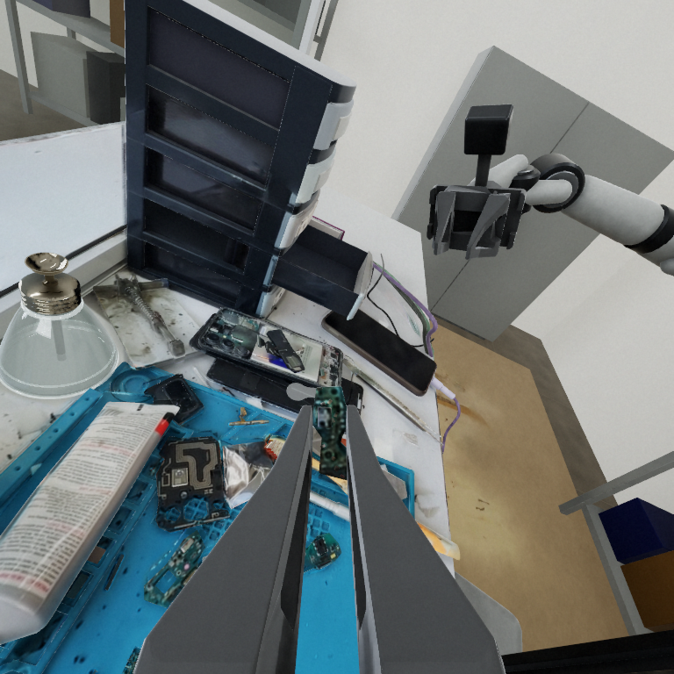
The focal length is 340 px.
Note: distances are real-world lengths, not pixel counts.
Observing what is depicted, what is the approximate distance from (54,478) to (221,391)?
0.139m

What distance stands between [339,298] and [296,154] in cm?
15.4

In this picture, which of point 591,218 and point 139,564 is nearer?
point 139,564

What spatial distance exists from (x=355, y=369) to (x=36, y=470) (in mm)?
301

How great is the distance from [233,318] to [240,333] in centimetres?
2.5

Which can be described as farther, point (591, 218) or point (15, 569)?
point (591, 218)

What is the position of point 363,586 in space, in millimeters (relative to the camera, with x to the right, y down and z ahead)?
(8, 74, 99)

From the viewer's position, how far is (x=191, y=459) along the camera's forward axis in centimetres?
26.8

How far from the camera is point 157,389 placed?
0.975 ft

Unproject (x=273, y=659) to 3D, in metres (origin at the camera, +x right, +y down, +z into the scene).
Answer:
(-0.012, 0.062, 0.065)

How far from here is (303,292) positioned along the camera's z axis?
0.392m

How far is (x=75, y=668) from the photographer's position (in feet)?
0.578

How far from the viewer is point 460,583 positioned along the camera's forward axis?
799 millimetres

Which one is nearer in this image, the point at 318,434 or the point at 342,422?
the point at 342,422

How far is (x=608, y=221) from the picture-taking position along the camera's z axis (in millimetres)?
455

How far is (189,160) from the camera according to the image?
12.37 inches

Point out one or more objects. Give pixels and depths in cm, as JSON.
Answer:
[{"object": "metal holder", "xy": [156, 333], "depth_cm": 33.2}, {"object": "clear dispensing bottle", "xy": [44, 341], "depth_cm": 24.4}, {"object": "large glue tube", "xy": [37, 537], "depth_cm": 17.6}]

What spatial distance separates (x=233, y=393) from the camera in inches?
13.03
